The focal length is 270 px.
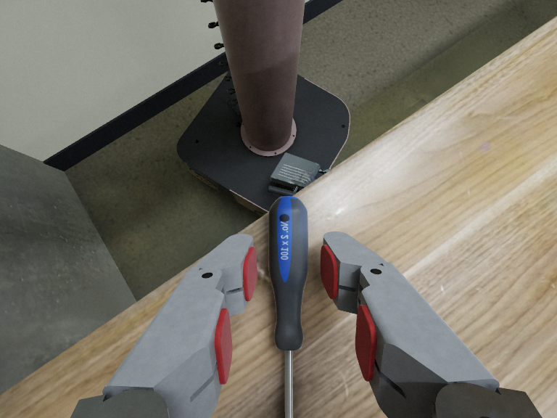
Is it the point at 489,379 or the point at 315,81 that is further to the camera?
the point at 315,81

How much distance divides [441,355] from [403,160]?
187 millimetres

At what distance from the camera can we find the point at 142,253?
3.556 feet

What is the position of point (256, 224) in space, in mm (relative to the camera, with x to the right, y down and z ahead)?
(-19, 14, 232)

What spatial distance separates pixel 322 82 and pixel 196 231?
0.880m

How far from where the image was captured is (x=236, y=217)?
111.4 cm

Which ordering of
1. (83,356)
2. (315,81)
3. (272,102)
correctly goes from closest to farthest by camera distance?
(83,356) → (272,102) → (315,81)

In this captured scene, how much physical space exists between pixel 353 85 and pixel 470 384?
4.403ft

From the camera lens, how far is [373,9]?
131.4 cm

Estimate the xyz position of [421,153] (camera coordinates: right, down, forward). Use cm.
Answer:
(13.1, -5.1, 24.5)

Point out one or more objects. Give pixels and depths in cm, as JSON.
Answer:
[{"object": "screwdriver", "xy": [281, 212], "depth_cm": 19.9}]

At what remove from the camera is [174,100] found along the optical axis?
1195 millimetres

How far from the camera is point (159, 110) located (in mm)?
1192

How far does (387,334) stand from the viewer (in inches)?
4.06

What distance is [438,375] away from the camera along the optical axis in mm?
86

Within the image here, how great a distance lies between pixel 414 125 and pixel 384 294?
189mm

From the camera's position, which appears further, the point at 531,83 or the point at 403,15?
the point at 403,15

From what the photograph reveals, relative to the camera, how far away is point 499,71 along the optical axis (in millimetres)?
261
